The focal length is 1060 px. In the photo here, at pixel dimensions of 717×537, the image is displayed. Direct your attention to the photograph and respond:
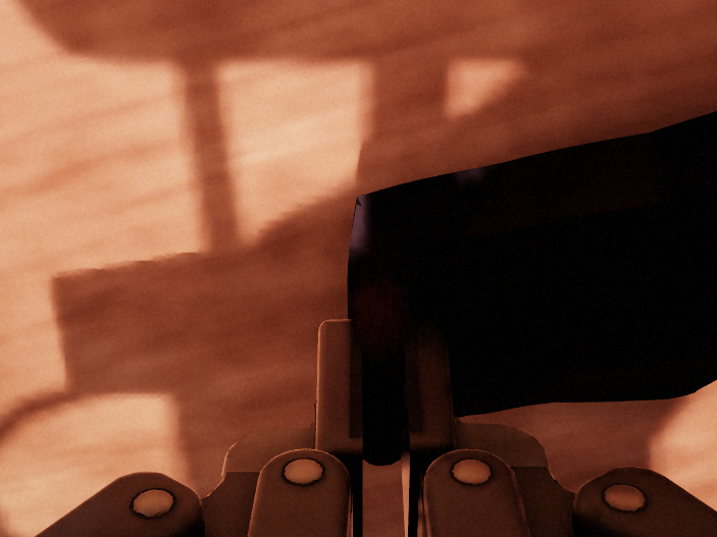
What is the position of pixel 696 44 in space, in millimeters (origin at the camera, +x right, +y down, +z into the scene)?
(61, -41, 194)

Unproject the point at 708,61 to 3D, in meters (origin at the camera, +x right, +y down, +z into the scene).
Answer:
(0.064, -0.038, 0.195)

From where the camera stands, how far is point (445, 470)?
0.444 ft

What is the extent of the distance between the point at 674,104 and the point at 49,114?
0.384 feet

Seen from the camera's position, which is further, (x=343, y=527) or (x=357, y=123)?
(x=357, y=123)

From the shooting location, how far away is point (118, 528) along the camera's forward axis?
0.413 ft

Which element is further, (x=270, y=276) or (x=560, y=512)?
(x=270, y=276)

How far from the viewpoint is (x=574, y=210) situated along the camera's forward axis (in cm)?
16.4

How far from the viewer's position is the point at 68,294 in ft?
0.717

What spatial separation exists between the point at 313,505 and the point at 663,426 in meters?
0.132

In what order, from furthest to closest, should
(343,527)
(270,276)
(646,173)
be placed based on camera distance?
(270,276) → (646,173) → (343,527)

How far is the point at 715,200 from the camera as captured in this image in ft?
0.541

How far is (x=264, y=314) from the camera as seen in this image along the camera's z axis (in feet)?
0.727

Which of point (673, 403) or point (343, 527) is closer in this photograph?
point (343, 527)

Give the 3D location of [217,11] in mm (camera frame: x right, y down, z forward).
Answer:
(-25, -46, 189)

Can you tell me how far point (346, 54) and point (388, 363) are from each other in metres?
0.062

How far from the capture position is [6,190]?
20.6 cm

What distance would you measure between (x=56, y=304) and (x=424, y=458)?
0.349 ft

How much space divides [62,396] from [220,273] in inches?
1.88

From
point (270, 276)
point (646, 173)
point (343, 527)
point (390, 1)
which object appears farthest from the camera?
point (270, 276)

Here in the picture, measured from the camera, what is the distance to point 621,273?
17.2cm

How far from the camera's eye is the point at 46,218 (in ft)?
0.687

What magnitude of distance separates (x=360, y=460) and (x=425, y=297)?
0.124ft
